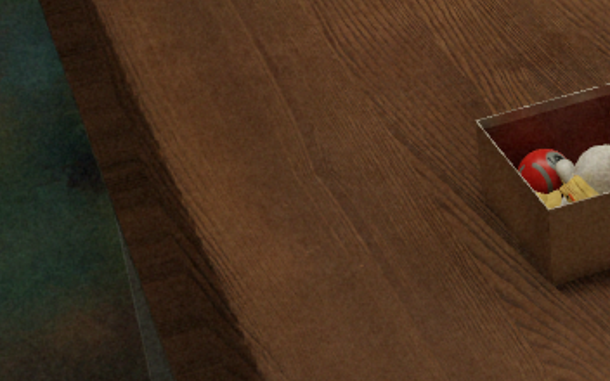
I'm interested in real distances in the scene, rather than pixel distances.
Q: The point at <460, 158> and the point at <434, 276>: distance? Tell me briefly.
A: It's about 22cm.
Q: The point at <467, 106> and the point at <444, 38>: distance? Tell me briefly.
A: It's about 17cm.
Q: The point at <212, 222> and the point at <92, 12>: distance? Tell me briefly.
A: It's about 55cm.
Q: Do you think the point at <434, 276> or the point at <444, 38> is closer to the camera? Tell me briefly.
A: I'd say the point at <434, 276>.
Q: What depth does the camera see the point at <212, 222> at? Tell me briefly.
A: Maybe 202cm.
